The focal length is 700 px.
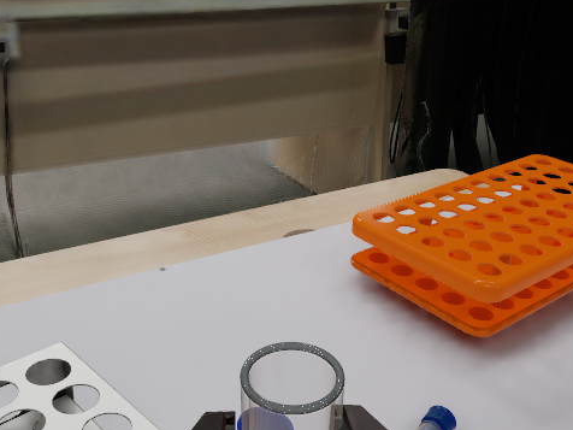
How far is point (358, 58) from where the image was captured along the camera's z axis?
193.5cm

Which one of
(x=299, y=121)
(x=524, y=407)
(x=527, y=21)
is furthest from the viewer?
(x=299, y=121)

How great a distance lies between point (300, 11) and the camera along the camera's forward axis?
1.789 metres

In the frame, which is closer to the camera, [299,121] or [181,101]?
[181,101]

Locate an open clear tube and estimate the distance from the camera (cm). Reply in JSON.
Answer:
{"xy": [288, 392], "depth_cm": 11.1}

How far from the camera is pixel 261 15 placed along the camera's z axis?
5.702 feet

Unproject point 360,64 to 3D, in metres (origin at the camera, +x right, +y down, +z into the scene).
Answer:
(0.204, -0.417, 1.946)

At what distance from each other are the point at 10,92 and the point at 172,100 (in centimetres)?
38.0

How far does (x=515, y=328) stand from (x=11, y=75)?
1.314 meters

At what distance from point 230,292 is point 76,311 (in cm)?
10.6

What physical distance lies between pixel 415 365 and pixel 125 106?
1.344 metres

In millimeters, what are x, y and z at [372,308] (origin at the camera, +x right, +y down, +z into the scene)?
(59, 65, 487)

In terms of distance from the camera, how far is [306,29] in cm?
181.8

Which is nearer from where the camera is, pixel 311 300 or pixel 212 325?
pixel 212 325

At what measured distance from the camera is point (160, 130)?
5.622 feet

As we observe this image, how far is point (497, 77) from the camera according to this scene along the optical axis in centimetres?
161.6

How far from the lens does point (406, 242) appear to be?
0.466 meters

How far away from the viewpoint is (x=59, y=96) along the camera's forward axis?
1558 millimetres

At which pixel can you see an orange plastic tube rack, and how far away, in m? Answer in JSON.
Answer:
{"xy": [526, 243], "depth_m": 0.472}
